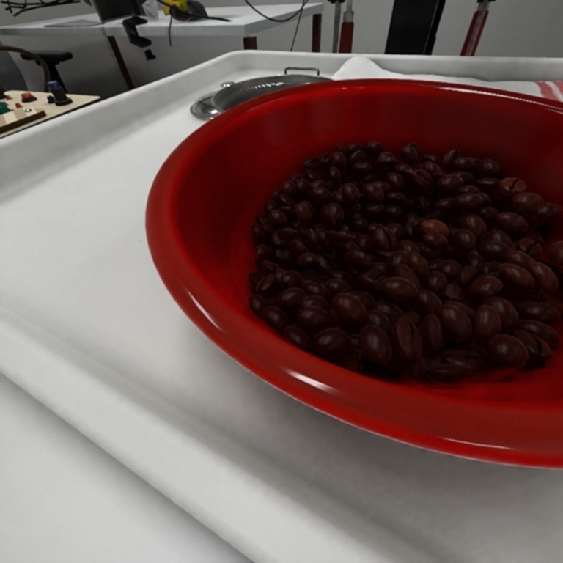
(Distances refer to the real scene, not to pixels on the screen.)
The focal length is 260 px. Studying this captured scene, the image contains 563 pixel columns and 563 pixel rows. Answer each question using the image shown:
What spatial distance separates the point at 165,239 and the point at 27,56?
1940 mm

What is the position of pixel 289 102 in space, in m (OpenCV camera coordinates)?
(0.004, -0.088, 0.129)

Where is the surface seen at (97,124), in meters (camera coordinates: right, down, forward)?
(-0.172, -0.147, 0.244)

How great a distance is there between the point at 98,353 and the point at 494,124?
19.9 centimetres

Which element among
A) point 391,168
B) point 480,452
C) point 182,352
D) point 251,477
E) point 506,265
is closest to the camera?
point 480,452

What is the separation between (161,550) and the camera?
0.072m

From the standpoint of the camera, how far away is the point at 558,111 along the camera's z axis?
10.1 centimetres

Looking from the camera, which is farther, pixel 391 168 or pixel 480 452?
pixel 391 168

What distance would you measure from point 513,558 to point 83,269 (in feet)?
0.659

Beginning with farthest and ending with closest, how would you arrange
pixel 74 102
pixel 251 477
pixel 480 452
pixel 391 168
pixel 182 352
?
pixel 74 102 > pixel 391 168 > pixel 182 352 > pixel 251 477 > pixel 480 452

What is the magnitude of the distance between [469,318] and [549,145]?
0.089 metres

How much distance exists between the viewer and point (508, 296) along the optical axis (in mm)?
86

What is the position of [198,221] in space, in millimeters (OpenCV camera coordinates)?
(-29, -21, 91)

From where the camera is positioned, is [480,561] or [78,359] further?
[78,359]

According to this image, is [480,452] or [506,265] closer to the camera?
[480,452]

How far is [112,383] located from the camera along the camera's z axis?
7.9 cm

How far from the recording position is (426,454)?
8.1cm

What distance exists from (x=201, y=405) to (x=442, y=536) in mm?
79

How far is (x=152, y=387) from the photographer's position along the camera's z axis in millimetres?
96

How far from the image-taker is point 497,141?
0.118 m

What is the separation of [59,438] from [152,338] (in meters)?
0.044

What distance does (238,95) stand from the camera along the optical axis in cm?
22.1

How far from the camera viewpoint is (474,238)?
0.097 meters
